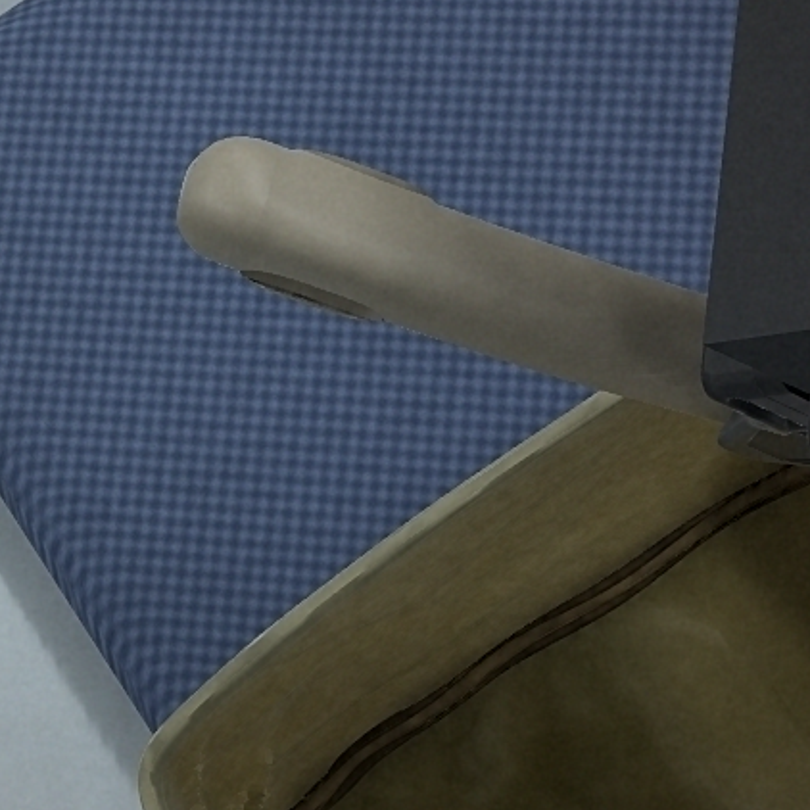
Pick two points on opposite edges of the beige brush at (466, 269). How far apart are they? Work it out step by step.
True size ≈ 2.5 cm
Edges: (443, 340), (483, 221)
Size in pixels = √((483 − 443)² + (340 − 221)²) = 126 px
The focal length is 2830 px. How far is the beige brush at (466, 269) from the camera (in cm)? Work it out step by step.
Distance = focal length × true size / size in pixels = 2830 × 2.5 / 126 = 56.2 cm
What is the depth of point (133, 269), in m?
0.912
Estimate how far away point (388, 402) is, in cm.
88.2
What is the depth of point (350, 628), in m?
0.764
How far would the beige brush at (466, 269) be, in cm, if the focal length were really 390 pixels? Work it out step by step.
Distance = focal length × true size / size in pixels = 390 × 2.5 / 126 = 7.7 cm
